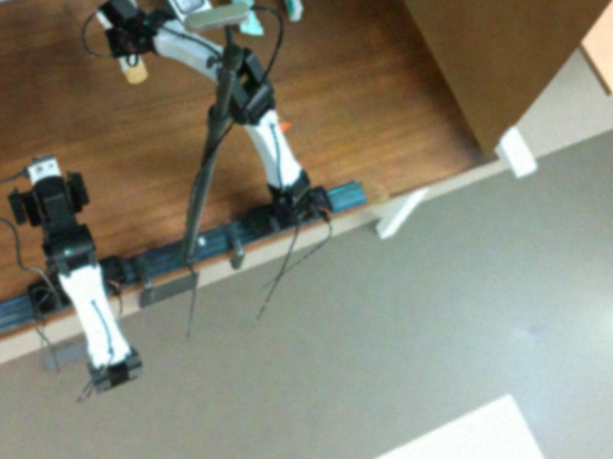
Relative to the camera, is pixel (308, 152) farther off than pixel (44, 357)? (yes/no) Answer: no
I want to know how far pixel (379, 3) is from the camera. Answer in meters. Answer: about 2.27 m
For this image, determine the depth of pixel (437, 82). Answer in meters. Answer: about 2.21 m
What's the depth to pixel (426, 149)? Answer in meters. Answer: about 2.14 m
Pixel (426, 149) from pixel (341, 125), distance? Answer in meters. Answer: about 0.23 m
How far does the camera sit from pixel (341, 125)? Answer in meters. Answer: about 2.12 m
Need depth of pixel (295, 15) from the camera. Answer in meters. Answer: about 2.17 m
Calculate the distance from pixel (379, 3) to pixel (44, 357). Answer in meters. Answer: about 1.39 m
